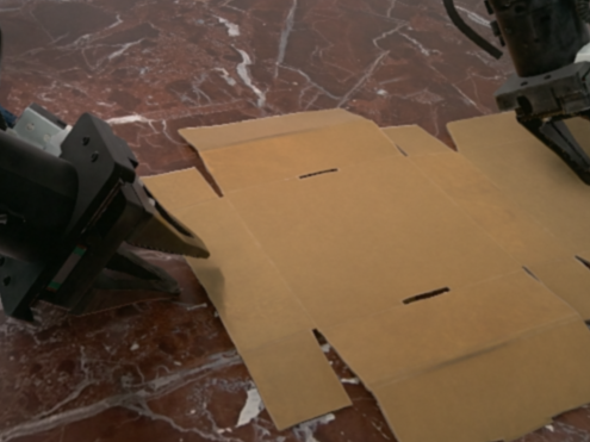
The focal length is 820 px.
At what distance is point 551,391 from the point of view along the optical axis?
448 mm

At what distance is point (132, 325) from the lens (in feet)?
1.567

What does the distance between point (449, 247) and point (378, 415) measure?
0.481 ft

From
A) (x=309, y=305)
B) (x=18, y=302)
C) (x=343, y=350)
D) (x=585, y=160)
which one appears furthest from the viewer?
(x=585, y=160)

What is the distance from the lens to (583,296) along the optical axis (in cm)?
51.8

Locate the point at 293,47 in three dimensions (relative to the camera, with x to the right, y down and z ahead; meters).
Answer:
(-0.001, -0.171, 0.800)

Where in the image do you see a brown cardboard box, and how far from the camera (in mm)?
(323, 241), 536 mm

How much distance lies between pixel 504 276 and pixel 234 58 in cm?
36.9

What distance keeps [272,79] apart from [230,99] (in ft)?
0.183

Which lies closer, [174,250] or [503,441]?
[503,441]

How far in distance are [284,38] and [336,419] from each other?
480mm

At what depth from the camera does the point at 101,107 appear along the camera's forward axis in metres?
0.679

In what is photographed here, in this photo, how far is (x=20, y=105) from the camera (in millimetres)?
673

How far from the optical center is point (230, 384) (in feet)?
1.465

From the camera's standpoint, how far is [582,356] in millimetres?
467

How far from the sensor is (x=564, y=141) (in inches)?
24.48

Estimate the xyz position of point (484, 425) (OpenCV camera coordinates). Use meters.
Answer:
(0.099, 0.108, 0.427)

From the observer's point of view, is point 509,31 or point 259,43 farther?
point 259,43
